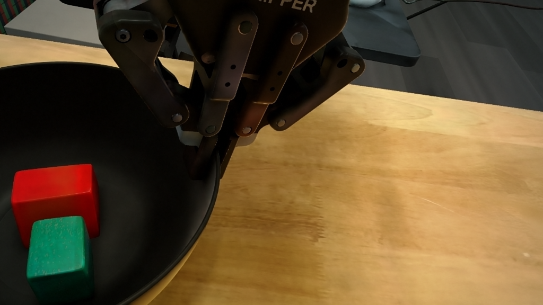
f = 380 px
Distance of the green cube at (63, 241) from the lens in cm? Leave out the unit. 19.0
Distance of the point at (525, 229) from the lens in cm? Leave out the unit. 33.5
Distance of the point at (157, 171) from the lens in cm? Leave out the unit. 26.1
